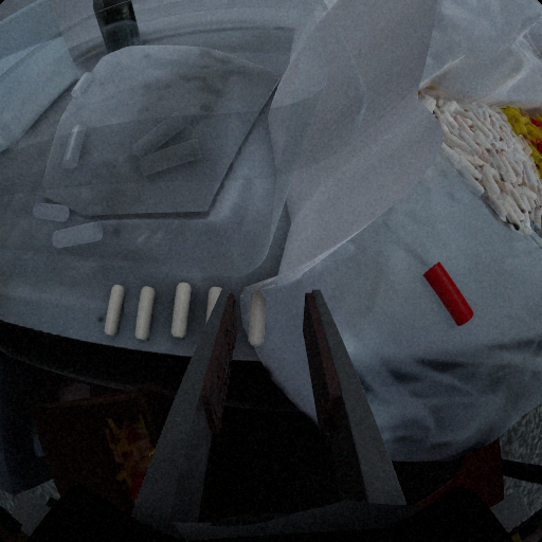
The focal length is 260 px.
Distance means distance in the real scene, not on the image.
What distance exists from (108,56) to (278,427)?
2.125 ft

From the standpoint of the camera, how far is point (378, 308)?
15.0 centimetres

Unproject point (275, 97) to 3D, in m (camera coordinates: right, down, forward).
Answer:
(0.004, -0.144, 0.185)

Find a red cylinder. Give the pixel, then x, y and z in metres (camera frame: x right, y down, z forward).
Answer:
[452, 293], at (0.117, 0.015, 0.140)

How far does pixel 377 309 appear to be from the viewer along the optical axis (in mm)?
150

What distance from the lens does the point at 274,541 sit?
10 millimetres

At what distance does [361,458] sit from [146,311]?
0.14m

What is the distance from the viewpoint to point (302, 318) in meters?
0.15

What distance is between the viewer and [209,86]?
204 mm

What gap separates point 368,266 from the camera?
16.1cm

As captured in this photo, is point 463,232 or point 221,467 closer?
point 463,232

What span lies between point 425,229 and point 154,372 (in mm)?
262

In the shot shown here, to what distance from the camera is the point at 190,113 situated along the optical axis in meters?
0.19

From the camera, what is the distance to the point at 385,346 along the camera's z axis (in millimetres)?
141

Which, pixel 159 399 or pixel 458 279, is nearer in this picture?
pixel 458 279

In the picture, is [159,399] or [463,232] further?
[159,399]

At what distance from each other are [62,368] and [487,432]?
15.18 inches

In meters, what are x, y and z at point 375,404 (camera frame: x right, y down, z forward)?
(0.057, 0.073, 0.123)

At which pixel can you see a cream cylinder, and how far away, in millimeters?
(253, 328), 138 millimeters
